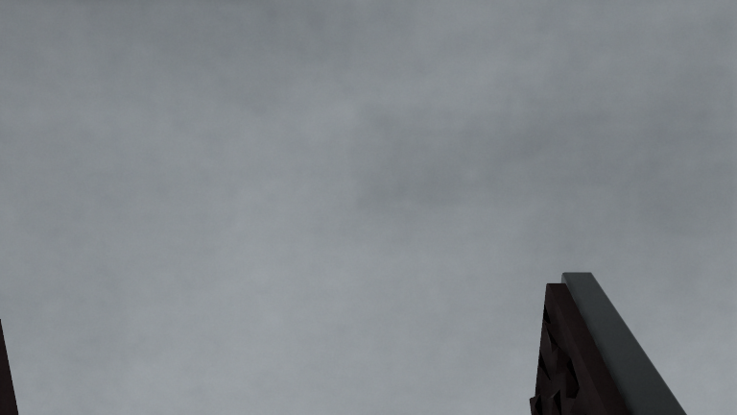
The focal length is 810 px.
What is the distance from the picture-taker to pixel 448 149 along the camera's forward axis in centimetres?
15.3

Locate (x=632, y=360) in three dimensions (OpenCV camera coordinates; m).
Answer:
(0.025, 0.014, 0.076)

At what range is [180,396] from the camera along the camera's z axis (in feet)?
0.60

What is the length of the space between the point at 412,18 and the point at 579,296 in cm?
6.9

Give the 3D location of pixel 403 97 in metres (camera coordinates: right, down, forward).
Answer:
(0.006, -0.020, 0.148)

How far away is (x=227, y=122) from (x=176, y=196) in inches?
0.77

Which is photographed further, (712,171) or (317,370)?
(317,370)

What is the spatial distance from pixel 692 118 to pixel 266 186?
0.08 meters

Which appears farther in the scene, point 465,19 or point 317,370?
point 317,370

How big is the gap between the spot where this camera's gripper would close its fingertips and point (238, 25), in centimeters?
6.7

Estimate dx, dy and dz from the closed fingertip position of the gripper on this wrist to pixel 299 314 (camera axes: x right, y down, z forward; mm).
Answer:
(-3, 6, 76)

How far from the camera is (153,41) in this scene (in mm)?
143

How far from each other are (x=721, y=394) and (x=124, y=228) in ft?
0.45

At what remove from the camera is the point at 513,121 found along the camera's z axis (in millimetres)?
151

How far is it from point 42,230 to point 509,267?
0.10 metres

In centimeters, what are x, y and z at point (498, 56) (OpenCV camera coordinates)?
(2.3, -2.7, 14.4)

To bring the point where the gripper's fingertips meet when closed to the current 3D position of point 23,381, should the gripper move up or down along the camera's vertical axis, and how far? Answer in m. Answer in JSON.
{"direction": "down", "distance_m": 0.022}

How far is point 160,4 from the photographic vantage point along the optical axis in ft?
0.46

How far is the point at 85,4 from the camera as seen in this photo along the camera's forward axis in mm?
139

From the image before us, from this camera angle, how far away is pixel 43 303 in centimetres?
17.1

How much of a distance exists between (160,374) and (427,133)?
82mm

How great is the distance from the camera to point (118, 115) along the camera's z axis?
5.90 inches

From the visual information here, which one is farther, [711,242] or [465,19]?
[711,242]

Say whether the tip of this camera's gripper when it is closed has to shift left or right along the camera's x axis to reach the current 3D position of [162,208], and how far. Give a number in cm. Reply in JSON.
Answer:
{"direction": "left", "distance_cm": 2.9}

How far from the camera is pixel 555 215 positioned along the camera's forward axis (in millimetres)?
161
